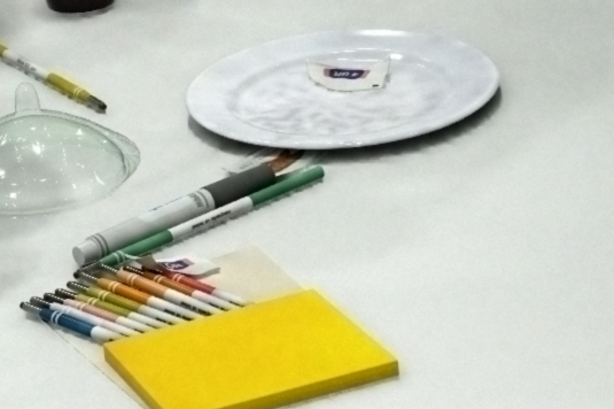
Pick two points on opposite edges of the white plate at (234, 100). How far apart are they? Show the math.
Real size ≈ 18.9 cm
Opposite edges: (185, 100), (500, 76)
Size in pixels = √((500 − 185)² + (100 − 76)²) = 316 px
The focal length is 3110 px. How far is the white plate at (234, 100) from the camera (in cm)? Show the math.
Depth = focal length × real size ÷ size in pixels = 3110 × 18.9 ÷ 316 = 186.0 cm
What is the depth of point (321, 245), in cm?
170.0
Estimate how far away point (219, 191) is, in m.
1.742
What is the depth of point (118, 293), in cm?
165.7
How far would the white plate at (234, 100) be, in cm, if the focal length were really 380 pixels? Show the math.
Depth = focal length × real size ÷ size in pixels = 380 × 18.9 ÷ 316 = 22.7 cm
